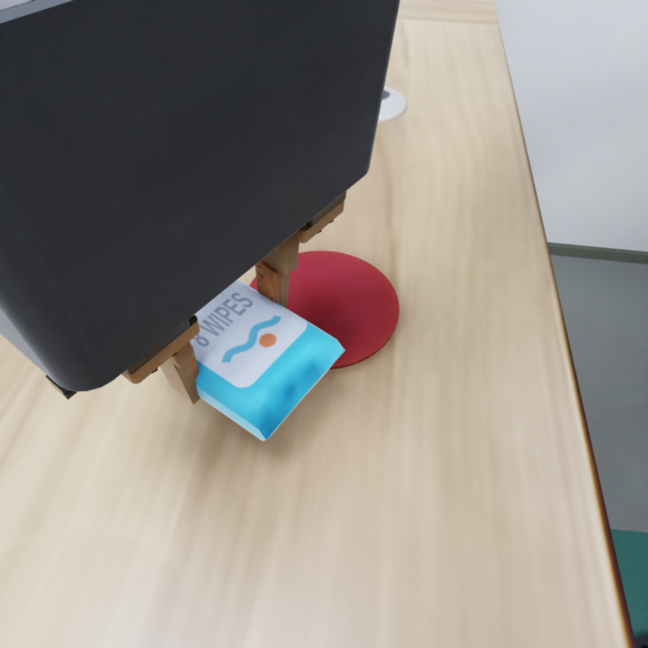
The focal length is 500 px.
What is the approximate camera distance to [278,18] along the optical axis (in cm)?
11.2

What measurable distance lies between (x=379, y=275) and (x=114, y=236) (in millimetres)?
218

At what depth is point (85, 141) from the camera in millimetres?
89

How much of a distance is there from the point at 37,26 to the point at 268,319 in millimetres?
153

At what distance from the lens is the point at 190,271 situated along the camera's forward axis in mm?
136

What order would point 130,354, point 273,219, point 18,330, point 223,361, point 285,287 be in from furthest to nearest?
1. point 285,287
2. point 223,361
3. point 273,219
4. point 130,354
5. point 18,330

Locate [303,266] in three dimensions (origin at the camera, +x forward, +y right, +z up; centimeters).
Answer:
(31.5, -1.3, 3.7)

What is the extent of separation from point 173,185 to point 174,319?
0.042 metres

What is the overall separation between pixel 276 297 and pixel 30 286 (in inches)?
5.23

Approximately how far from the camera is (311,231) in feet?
0.625

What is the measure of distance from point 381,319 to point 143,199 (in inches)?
7.66

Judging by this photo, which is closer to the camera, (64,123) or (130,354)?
(64,123)

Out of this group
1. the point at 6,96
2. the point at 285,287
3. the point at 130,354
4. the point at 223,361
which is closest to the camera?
the point at 6,96

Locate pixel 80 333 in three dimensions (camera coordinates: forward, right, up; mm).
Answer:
(114, -56, -2)

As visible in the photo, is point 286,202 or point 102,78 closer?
point 102,78

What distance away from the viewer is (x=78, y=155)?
8.9 cm

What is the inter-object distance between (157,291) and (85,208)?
1.37 inches

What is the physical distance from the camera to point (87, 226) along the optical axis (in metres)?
0.099

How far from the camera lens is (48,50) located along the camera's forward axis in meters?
0.076

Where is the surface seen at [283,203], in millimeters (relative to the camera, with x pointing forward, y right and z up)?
(156, -13, 38)

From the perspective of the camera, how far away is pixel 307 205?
0.558ft

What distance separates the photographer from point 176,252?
0.415 feet

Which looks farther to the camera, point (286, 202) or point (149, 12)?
point (286, 202)
